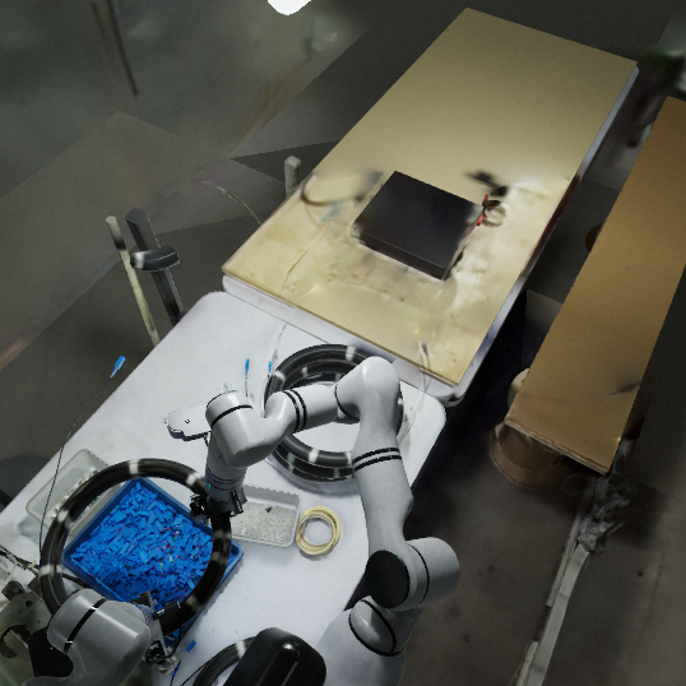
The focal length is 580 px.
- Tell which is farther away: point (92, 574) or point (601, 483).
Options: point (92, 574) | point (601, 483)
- point (601, 483)
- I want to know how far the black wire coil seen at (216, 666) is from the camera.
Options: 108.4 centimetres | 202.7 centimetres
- 108.4 centimetres
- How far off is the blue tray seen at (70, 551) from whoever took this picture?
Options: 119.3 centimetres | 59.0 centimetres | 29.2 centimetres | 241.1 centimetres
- 119.3 centimetres
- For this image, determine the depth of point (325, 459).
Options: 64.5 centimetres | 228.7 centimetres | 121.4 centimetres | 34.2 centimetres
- 121.4 centimetres
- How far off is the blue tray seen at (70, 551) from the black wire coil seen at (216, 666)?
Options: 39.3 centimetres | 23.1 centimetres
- 39.3 centimetres
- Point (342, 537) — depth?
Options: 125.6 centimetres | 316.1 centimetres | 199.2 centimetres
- 125.6 centimetres
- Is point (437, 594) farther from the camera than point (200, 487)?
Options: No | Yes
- No
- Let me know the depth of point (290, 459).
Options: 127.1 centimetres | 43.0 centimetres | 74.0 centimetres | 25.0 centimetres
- 127.1 centimetres
